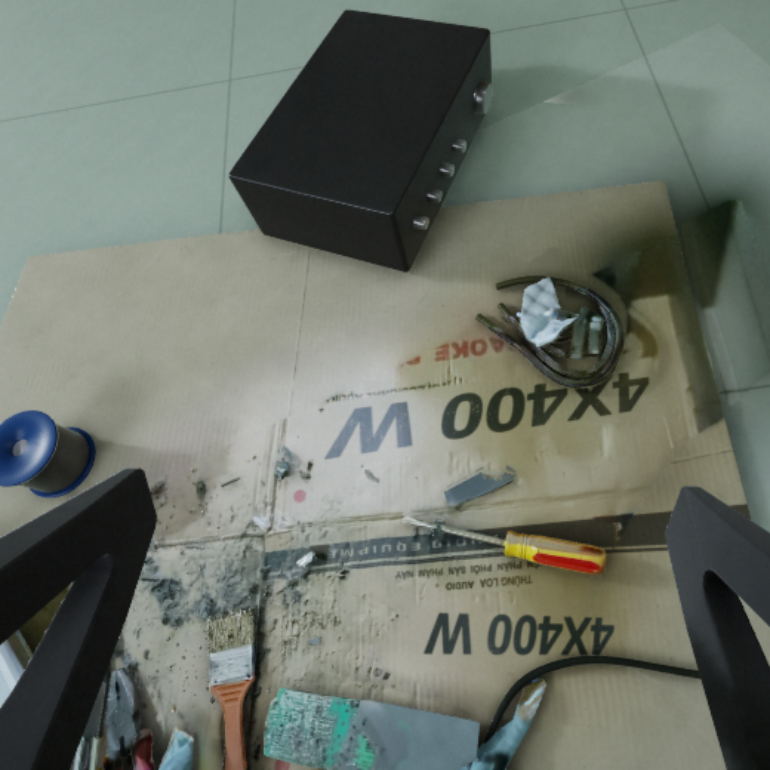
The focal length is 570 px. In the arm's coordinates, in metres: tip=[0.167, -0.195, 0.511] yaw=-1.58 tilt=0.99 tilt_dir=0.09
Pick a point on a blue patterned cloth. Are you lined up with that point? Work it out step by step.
Blue patterned cloth: at (524, 712)
Going straight down, the gripper lands at: (487, 591)
Gap right in the picture ≈ 0.028 m
Gap up in the picture ≈ -0.089 m
Picture right, in the arm's axes = (cos(yaw), sin(yaw)) = (cos(-1.58), sin(-1.58)) = (-0.009, -1.000)
Picture up, in the arm's axes = (-sin(yaw), cos(yaw)) = (1.000, -0.009)
Move = gap right × picture right + gap up × picture up = 0.028 × (-0.009, -1.000) + (-0.089) × (1.000, -0.009) = (-0.089, -0.027) m
Target = tip + move = (0.167, -0.195) + (-0.089, -0.027) = (0.078, -0.222) m
Distance to move = √((-0.089)² + (-0.027)²) = 0.093 m
Lined up (within 0.02 m)? 0.093 ≥ 0.02, so no
